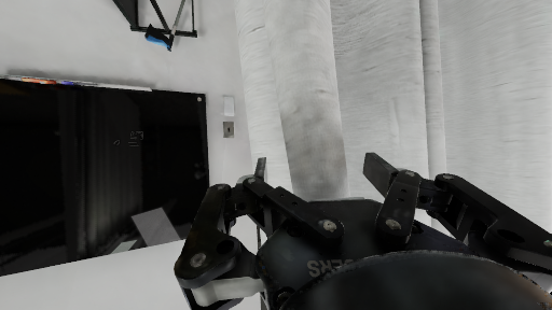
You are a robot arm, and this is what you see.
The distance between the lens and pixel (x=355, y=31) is 0.238 meters.
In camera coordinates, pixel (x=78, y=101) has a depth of 0.926 meters.
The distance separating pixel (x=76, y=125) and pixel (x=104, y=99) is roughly 0.182 meters.
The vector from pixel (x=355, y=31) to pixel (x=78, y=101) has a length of 1.319 meters.
